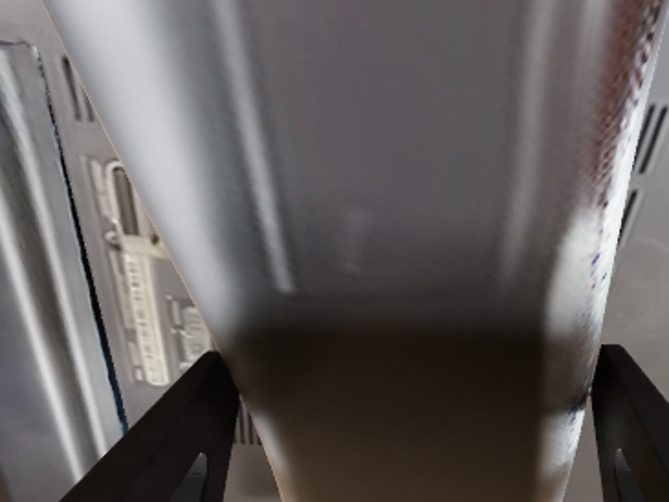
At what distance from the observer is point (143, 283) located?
0.156m

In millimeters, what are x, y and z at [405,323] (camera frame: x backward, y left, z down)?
(-77, -9, 8)

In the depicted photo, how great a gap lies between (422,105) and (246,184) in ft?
0.067

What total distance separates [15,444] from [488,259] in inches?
6.81

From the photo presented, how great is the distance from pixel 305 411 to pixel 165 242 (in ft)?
0.115

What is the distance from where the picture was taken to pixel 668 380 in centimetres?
15.7

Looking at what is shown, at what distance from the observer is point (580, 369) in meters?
0.080

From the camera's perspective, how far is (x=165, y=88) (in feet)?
0.187

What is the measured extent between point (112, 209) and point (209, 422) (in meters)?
0.059

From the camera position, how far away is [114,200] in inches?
5.53

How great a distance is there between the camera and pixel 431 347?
0.079 meters

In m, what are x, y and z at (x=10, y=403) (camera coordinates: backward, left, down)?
(-0.186, 0.081, 0.037)

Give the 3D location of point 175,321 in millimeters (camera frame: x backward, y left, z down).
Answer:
(-164, 37, 15)

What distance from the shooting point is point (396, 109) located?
0.178 ft

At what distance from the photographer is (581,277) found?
6.7 centimetres

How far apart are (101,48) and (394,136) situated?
0.026 meters

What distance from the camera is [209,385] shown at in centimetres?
10.4
